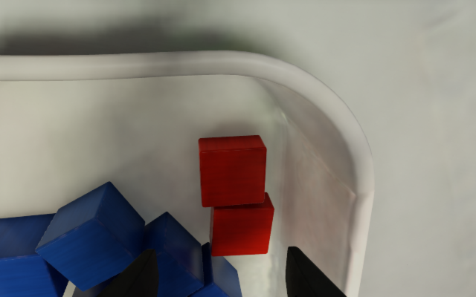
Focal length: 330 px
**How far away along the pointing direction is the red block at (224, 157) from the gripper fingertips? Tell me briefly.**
About 53 mm.

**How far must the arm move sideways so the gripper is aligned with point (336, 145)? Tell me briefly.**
Close to 40 mm right.

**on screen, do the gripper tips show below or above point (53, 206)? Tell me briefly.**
In the photo, the gripper tips are below point (53, 206).

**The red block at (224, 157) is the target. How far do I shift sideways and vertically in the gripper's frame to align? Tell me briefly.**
You'd move 1 mm right and 12 mm up.

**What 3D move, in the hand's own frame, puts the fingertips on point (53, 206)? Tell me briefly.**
Move 87 mm left, 17 mm down and 58 mm forward.

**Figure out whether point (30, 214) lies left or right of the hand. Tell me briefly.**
Point (30, 214)? left.

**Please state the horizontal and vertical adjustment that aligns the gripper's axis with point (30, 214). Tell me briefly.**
Go 99 mm left and 21 mm down.

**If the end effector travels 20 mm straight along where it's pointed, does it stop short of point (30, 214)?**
yes

